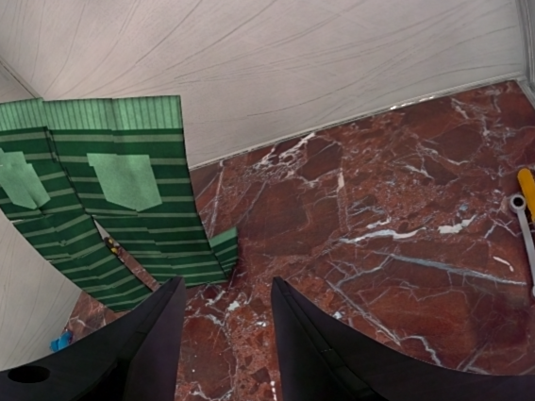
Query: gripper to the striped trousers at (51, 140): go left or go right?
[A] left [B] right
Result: [A]
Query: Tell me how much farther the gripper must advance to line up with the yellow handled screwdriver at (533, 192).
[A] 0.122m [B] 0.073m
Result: [A]
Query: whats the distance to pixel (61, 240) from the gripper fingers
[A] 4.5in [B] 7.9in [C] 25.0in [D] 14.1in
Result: [D]
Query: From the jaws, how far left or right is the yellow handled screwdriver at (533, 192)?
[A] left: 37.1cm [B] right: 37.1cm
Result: [B]
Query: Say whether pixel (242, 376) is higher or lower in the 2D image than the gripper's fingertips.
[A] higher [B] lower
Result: [B]
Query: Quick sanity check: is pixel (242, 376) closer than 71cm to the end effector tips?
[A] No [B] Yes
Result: [B]
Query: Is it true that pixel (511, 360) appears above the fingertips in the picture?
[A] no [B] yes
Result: [A]
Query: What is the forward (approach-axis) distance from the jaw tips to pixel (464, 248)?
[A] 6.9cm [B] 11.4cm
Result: [B]
